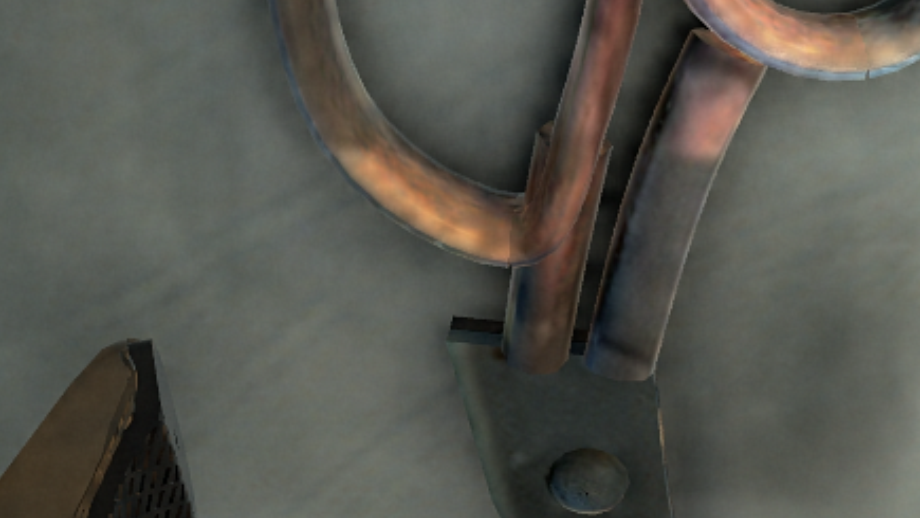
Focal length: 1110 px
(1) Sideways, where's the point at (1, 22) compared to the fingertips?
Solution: Left by 6.6 centimetres
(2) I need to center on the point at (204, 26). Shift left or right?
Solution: Left
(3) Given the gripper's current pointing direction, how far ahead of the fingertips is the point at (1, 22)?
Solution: 1.6 centimetres
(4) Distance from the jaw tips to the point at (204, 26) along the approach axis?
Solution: 1.7 centimetres
